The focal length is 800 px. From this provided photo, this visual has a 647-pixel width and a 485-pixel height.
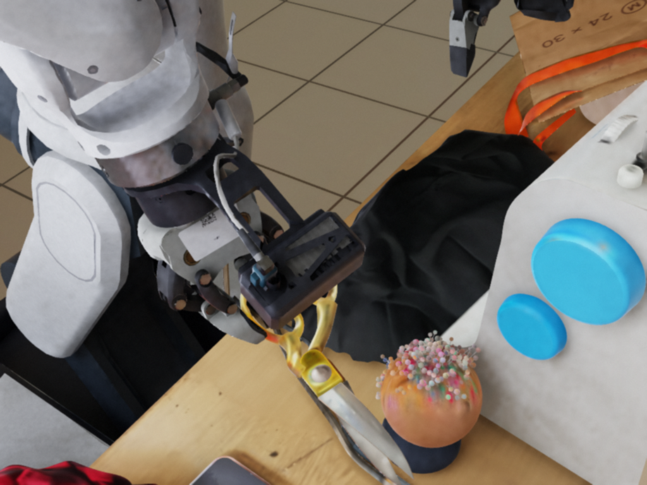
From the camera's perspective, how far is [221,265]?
52.1 cm

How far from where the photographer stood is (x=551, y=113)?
3.002 ft

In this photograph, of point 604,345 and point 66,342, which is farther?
point 66,342

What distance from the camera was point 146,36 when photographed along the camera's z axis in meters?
0.404

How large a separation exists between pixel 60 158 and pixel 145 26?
0.504m

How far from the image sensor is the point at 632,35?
0.932m

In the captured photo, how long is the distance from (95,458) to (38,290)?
26.7 cm

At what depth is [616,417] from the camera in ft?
1.879

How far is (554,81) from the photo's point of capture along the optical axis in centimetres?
95.2

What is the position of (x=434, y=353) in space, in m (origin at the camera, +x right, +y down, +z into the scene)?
(0.085, 0.085, 0.613)

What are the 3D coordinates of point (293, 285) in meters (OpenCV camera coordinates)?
(-0.016, 0.024, 0.435)

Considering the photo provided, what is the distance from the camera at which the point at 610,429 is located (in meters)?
0.584

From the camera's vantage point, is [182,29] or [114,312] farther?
[114,312]

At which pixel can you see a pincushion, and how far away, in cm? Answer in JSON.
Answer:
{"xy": [422, 377], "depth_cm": 61.0}

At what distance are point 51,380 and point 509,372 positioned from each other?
3.463ft

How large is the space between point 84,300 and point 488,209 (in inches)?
20.53

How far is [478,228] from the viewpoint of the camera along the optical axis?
0.830 m

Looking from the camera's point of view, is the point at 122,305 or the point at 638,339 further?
the point at 122,305

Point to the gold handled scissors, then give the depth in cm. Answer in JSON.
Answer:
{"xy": [360, 417], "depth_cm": 50.9}
